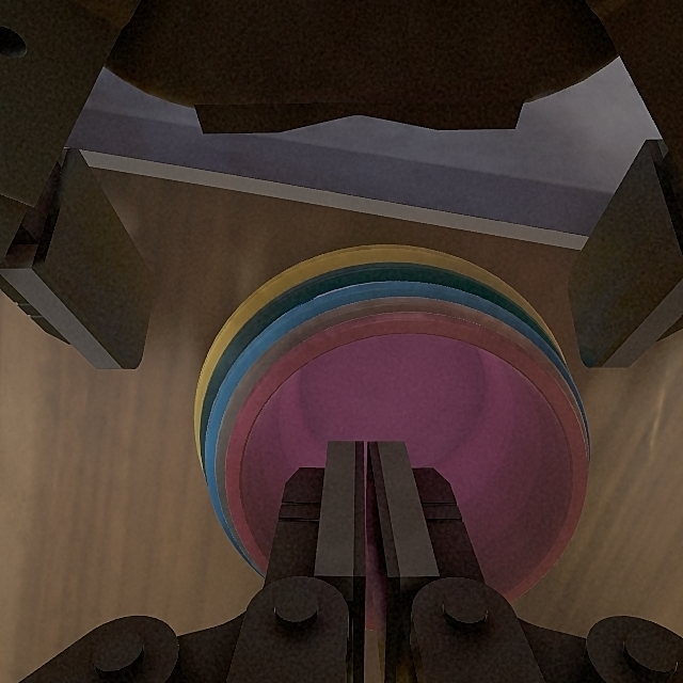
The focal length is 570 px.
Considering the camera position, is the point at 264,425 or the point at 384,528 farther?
the point at 264,425

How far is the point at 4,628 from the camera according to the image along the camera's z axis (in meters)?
0.21

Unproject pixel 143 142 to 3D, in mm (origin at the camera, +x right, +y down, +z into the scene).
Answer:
(-38, -38, 109)

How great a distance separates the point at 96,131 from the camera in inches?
4.27

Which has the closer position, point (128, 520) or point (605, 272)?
point (605, 272)

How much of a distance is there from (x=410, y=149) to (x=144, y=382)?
0.11 metres

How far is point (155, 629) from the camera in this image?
0.06m

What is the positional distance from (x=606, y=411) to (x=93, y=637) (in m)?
0.15

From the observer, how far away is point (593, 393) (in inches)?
6.75

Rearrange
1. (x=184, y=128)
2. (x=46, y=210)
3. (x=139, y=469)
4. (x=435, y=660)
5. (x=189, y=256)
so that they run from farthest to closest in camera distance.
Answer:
(x=139, y=469)
(x=189, y=256)
(x=184, y=128)
(x=46, y=210)
(x=435, y=660)

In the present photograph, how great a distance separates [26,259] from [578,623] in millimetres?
205

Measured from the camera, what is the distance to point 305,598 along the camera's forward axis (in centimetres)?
6.6

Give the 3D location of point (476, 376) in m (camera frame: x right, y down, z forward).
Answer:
(0.038, 0.010, 0.160)

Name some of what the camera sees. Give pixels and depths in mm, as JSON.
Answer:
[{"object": "grey cup", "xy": [242, 390], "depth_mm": 110}]

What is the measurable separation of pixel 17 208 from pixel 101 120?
54 mm

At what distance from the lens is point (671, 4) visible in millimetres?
38

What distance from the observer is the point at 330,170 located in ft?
0.36

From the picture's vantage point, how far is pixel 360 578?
2.87 inches
